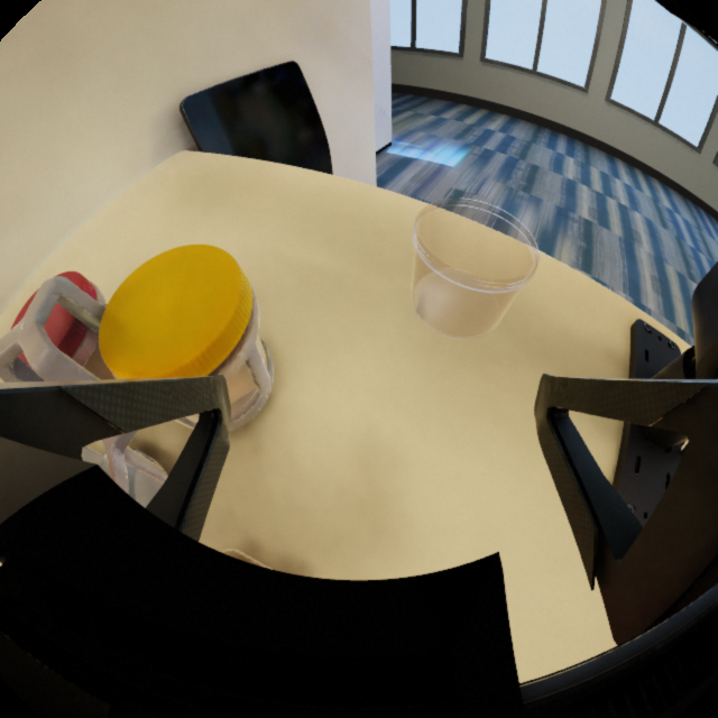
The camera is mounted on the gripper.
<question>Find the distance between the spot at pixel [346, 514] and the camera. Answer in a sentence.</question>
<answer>The depth is 184 millimeters.</answer>
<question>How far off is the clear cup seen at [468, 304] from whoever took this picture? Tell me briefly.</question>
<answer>Close to 202 millimeters.</answer>
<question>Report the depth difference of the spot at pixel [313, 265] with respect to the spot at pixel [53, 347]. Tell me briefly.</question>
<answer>183 millimeters.</answer>
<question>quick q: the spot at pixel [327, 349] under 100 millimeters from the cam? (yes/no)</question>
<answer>no</answer>
